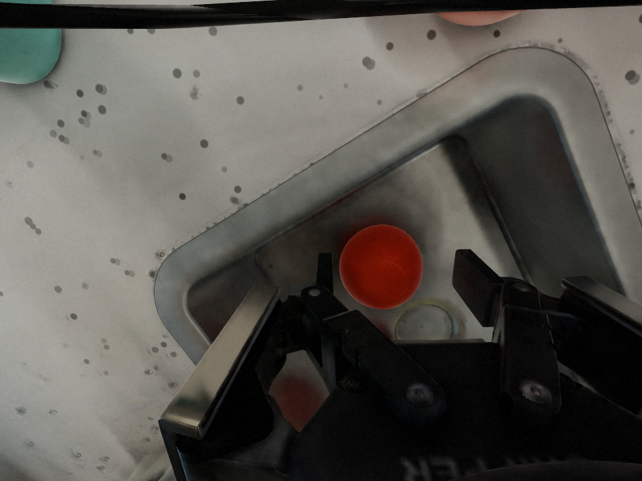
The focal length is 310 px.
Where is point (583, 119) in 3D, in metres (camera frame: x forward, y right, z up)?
(0.105, 0.088, 0.041)

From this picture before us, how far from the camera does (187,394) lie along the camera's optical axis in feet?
0.238

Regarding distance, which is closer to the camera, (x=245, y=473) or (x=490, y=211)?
(x=245, y=473)

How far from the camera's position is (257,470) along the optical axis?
67 mm

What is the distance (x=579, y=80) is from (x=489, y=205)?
8.5cm

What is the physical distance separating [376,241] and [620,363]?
99 millimetres

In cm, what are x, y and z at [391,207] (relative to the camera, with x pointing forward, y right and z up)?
(18.4, 4.1, 1.9)

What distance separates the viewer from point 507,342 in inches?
3.27

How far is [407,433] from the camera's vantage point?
0.222ft

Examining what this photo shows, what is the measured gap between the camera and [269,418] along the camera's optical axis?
0.074 m

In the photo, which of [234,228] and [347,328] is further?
[234,228]

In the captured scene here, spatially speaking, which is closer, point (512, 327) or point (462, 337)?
point (512, 327)

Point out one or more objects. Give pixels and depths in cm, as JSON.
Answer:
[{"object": "red ball", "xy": [388, 264], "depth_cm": 15.6}]

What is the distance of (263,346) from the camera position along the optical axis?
0.318 feet

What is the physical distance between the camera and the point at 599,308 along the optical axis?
0.330 feet

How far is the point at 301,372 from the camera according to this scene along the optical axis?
0.190 m

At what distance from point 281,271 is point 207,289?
0.058 m
